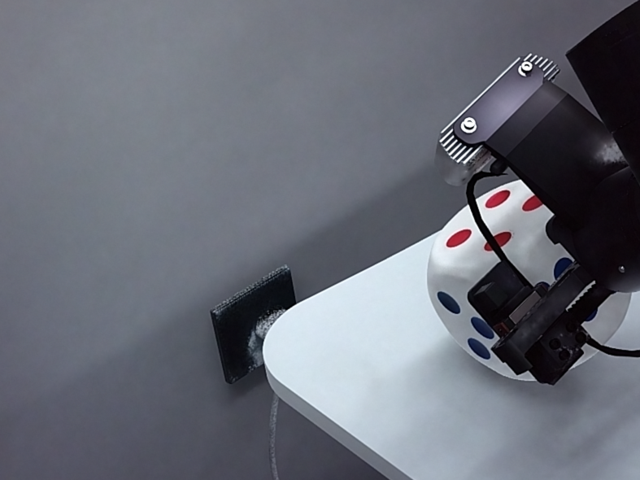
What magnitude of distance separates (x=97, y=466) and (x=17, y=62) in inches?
15.86

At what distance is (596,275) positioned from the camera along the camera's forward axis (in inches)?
31.81

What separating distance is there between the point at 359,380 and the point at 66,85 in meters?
0.405

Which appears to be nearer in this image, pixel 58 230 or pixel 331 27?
pixel 58 230

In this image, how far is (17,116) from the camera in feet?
4.058

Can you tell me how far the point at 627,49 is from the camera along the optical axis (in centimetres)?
71.9

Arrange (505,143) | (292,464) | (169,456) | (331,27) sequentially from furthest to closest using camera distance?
1. (292,464)
2. (169,456)
3. (331,27)
4. (505,143)

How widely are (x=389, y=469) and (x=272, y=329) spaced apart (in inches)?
5.38

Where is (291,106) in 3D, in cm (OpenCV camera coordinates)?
(-2.4, -11.3, 141.4)

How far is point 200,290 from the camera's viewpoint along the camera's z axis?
1438 millimetres

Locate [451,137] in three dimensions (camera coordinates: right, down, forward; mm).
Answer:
(64, -49, 810)

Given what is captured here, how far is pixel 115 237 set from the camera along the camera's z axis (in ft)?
4.429

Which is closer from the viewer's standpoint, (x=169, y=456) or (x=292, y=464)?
(x=169, y=456)

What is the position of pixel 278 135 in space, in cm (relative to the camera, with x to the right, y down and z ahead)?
(-3.5, -8.9, 141.9)

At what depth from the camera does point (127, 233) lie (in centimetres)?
135.6

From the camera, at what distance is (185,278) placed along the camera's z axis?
1.421 meters

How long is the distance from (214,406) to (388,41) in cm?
36.3

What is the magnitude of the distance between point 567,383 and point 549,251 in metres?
0.110

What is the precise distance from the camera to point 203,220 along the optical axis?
1.405m

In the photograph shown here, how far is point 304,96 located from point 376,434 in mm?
536

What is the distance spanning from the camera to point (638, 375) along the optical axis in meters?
0.948

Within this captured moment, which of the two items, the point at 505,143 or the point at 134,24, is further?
the point at 134,24

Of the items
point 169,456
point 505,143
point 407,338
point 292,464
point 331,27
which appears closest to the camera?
point 505,143
